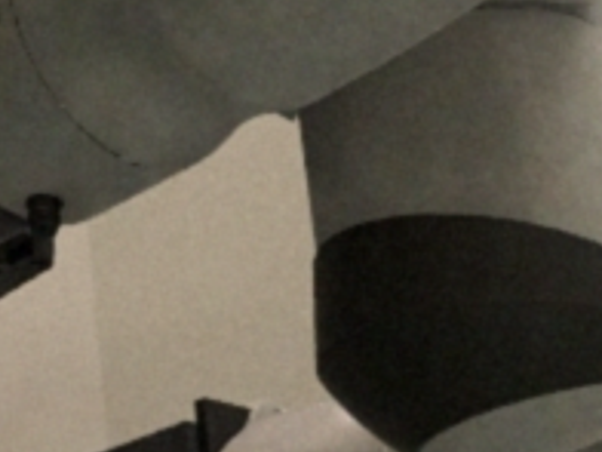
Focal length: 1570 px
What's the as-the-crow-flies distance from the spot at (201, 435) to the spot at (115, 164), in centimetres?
Roughly 61.3 centimeters in a straight line.
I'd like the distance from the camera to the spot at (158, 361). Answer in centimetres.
200.5 centimeters from the camera.
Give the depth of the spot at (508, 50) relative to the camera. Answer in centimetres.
About 43.7 centimeters from the camera.
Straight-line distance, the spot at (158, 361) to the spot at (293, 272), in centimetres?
Roughly 35.9 centimeters.
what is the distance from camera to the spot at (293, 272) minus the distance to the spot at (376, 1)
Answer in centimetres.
The spot at (293, 272) is farther by 191.9 centimeters.
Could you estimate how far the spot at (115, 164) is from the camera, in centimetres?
It's roughly 43.7 centimeters from the lens.
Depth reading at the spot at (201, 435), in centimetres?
About 103.0 centimeters.
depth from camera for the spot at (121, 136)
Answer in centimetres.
Its depth is about 42.7 centimeters.
